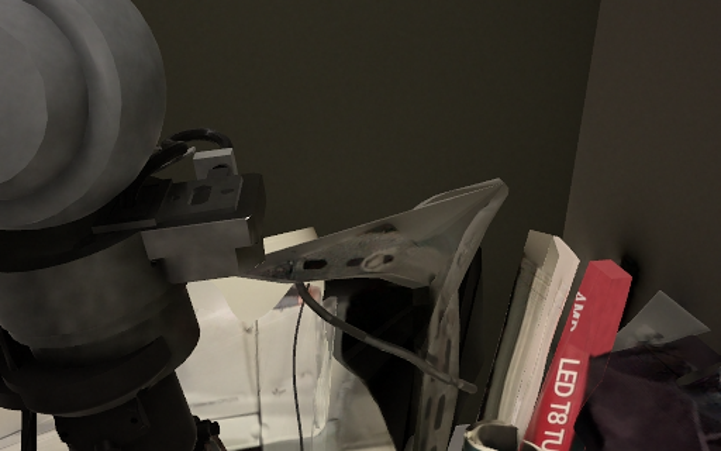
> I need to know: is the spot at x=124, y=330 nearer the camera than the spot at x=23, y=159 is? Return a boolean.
false
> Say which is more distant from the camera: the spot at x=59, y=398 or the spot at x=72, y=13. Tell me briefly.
Farther: the spot at x=59, y=398
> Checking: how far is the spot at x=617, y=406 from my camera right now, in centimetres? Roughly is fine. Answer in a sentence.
The spot at x=617, y=406 sits about 76 cm away.
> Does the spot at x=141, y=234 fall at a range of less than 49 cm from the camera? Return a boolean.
true
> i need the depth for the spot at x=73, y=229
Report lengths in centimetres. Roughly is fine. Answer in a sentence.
I'd say 32 cm.
